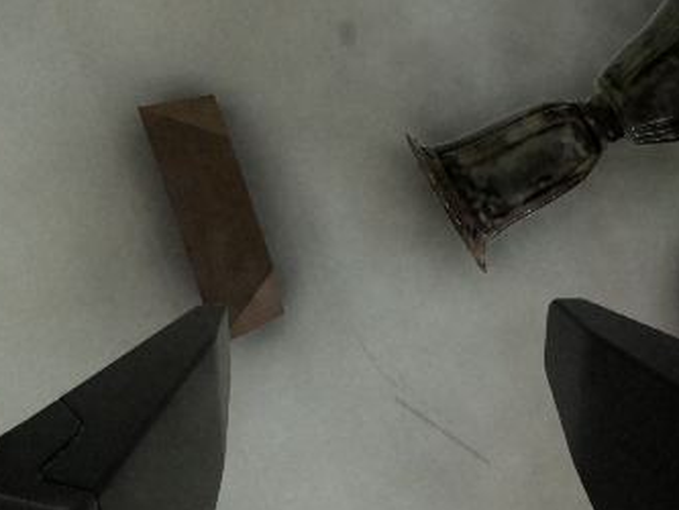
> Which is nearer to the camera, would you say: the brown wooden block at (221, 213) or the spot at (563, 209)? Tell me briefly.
The closer one is the brown wooden block at (221, 213).
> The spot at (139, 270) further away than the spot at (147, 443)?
Yes.
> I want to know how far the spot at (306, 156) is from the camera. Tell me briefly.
Around 23.0 centimetres.
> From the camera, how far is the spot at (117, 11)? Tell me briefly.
About 22.1 centimetres from the camera.
